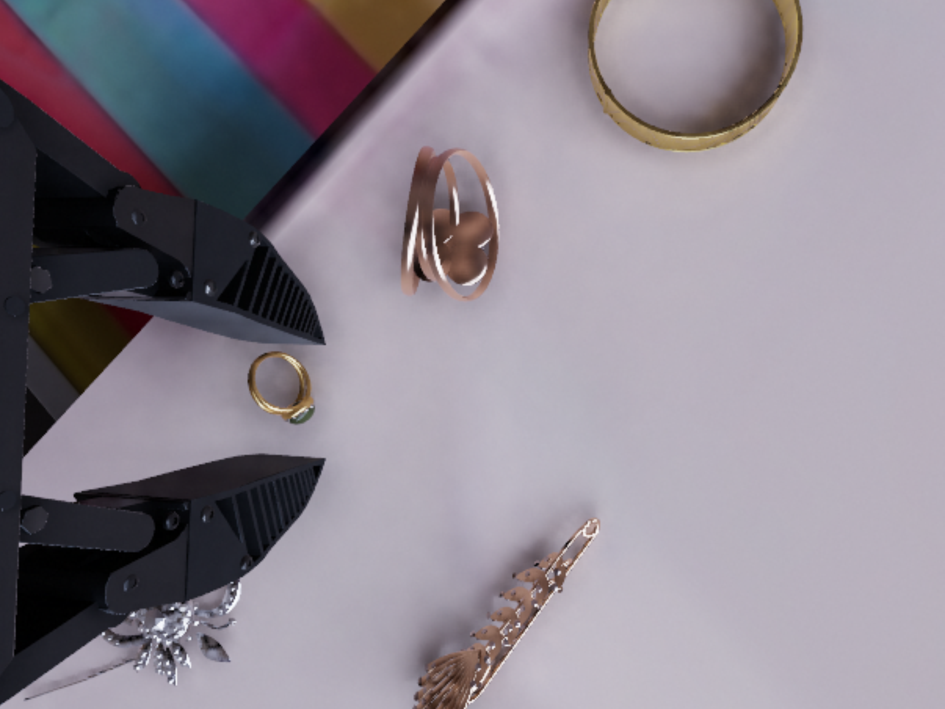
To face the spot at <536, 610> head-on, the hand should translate 0.08 m right and 0.07 m down.
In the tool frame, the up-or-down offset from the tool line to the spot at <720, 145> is 0.08 m up.
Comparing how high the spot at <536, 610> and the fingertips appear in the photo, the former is lower.
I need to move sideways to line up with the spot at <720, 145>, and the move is 0.14 m right.
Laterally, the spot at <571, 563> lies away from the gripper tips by 0.09 m right.
